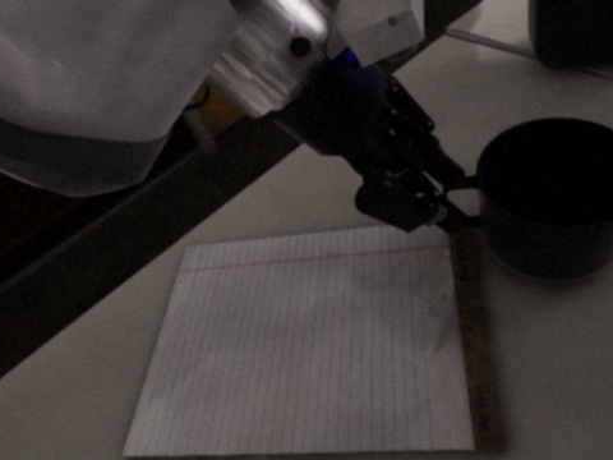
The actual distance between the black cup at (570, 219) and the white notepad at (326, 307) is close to 241mm.
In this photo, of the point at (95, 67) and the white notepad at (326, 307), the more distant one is the white notepad at (326, 307).
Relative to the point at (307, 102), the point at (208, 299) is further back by 174mm.
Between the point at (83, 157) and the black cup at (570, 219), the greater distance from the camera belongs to the black cup at (570, 219).
